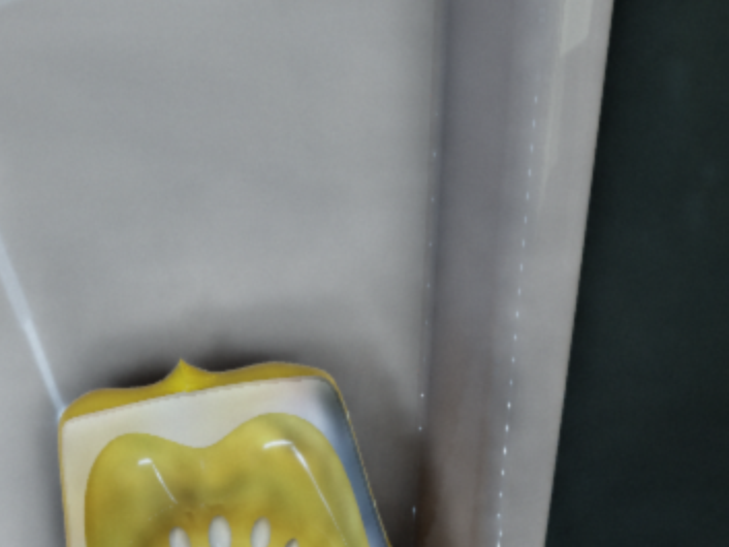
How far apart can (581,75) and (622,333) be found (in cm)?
3.4

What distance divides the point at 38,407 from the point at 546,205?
0.195 ft

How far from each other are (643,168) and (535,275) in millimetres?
21

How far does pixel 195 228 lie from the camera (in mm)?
74

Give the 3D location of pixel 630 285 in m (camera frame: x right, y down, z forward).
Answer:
(0.029, 0.002, 0.085)

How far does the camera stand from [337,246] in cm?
7.7

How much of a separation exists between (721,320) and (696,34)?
31 mm

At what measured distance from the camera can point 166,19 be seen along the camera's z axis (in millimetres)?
69

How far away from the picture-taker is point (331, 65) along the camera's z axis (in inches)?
2.85

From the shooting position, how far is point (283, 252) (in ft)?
0.251

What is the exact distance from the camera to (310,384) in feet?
0.232

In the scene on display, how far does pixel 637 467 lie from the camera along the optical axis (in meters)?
0.091

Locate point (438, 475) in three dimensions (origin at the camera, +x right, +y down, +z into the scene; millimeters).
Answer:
(8, 24, 83)

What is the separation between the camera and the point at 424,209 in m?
0.078

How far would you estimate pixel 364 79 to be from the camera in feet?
0.240

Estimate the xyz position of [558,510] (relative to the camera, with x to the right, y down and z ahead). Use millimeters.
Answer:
(24, 30, 92)

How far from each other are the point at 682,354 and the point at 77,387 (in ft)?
0.231

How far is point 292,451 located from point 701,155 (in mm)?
53
